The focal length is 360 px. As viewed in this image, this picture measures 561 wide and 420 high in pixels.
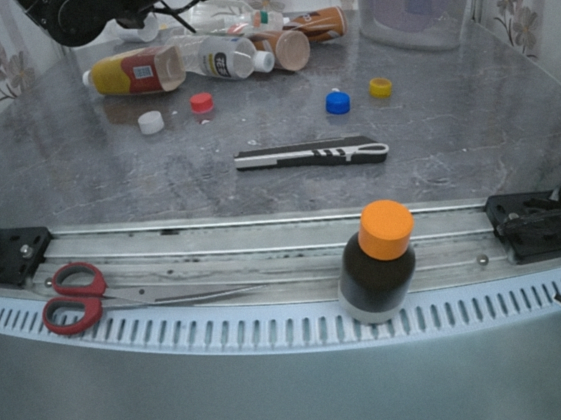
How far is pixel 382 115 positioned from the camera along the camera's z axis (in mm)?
406

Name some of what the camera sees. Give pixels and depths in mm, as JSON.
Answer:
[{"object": "red handled scissors", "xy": [203, 293], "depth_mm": 237}, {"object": "clear plastic bottle", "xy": [196, 50], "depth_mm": 491}]

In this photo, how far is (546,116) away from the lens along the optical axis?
0.39 meters

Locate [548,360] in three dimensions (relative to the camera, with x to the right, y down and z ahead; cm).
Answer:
(17.8, 10.1, 17.5)

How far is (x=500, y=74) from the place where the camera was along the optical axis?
0.49 m

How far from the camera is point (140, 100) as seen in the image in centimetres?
49.9

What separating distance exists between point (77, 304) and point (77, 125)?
350 mm

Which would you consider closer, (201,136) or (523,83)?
(201,136)

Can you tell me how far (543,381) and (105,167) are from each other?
1.507 feet

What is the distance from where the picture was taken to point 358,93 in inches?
17.74

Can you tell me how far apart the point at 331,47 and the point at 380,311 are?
52.3 cm

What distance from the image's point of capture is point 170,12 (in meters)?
0.31

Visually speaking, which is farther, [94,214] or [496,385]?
[94,214]

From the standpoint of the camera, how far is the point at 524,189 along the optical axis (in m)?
0.30

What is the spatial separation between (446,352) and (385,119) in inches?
11.15

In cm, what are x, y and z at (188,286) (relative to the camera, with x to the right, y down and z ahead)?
(-6.5, 5.5, 24.4)

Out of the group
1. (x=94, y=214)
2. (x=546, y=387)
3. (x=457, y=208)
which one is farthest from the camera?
(x=94, y=214)

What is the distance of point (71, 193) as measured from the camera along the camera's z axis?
1.154ft
